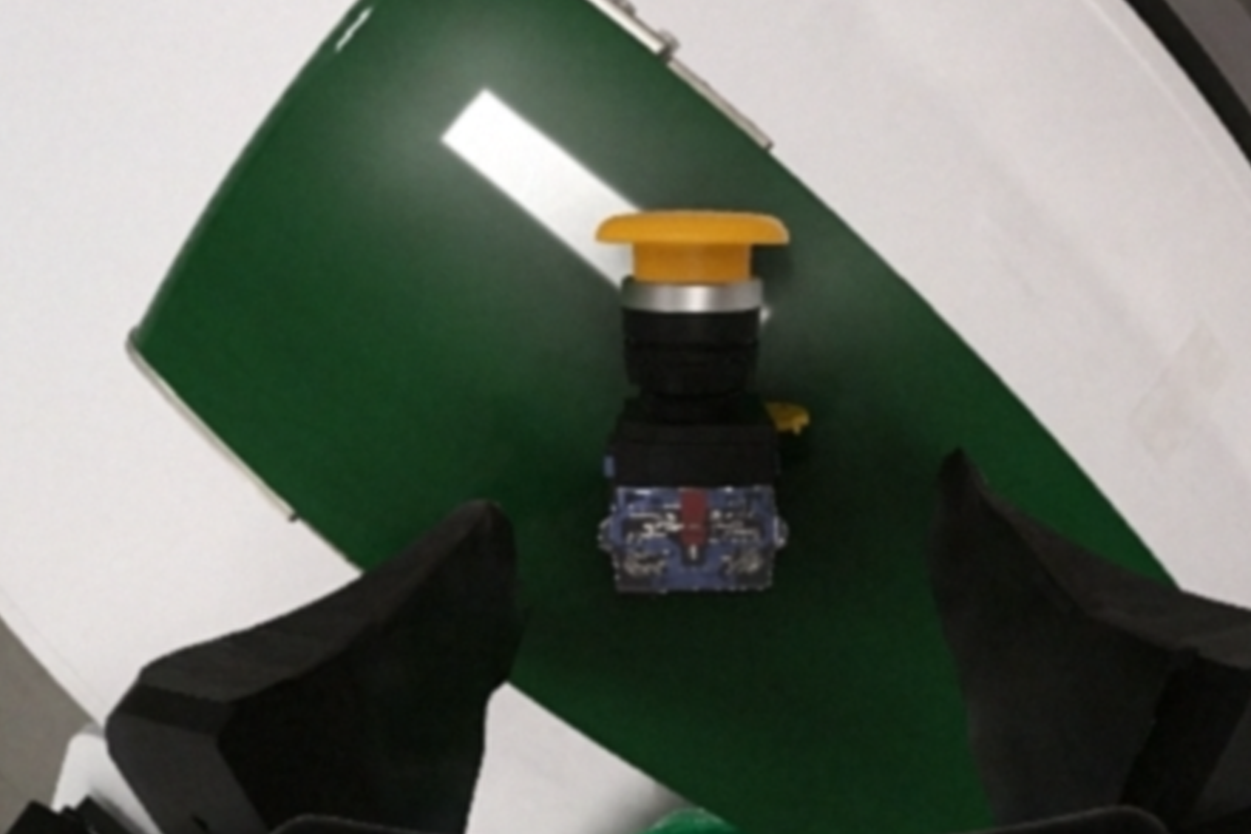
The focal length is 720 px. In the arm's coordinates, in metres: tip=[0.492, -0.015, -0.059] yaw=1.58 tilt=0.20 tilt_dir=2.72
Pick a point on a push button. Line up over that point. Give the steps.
Push button: at (707, 455)
Spot straight below the gripper: (713, 491)
Offset right in the image ≈ -0.001 m
Offset up in the image ≈ 0.008 m
Image right, in the arm's axes = (cos(yaw), sin(yaw)) = (cos(1.58), sin(1.58)) = (-0.009, 1.000)
Image up, in the arm's axes = (-sin(yaw), cos(yaw)) = (-1.000, -0.009)
Move = offset right × image right + offset up × image up = -0.001 × (-0.009, 1.000) + 0.008 × (-1.000, -0.009) = (-0.008, -0.001) m
Goal = tip + move = (0.492, -0.015) + (-0.008, -0.001) = (0.484, -0.016) m
Distance to move = √((-0.008)² + (-0.001)²) = 0.008 m
Lined up to begin with (within 0.02 m)? 0.008 < 0.02, so yes
